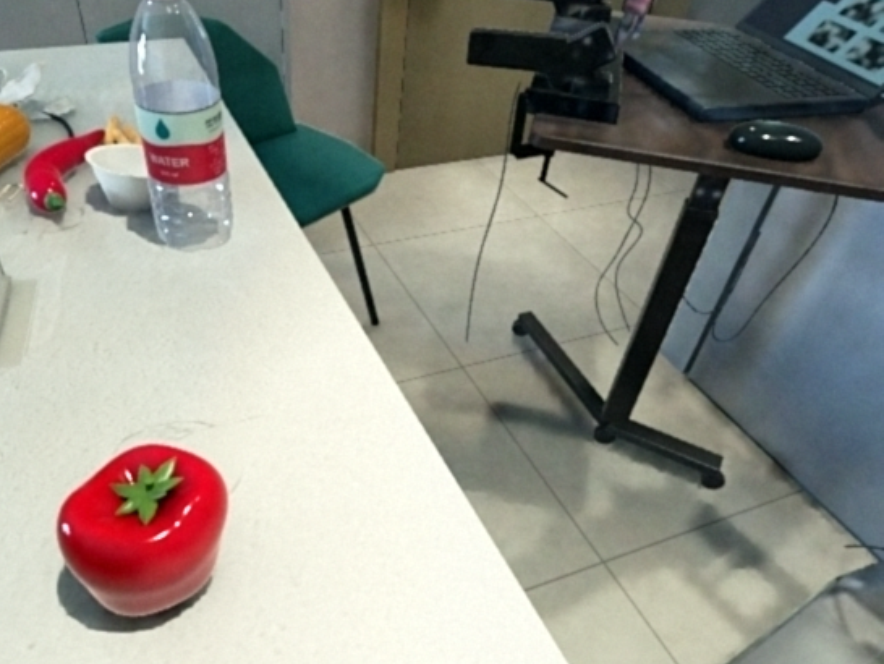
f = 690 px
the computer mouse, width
4.9 centimetres.
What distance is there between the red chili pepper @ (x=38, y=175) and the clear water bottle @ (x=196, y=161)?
17.3 centimetres.
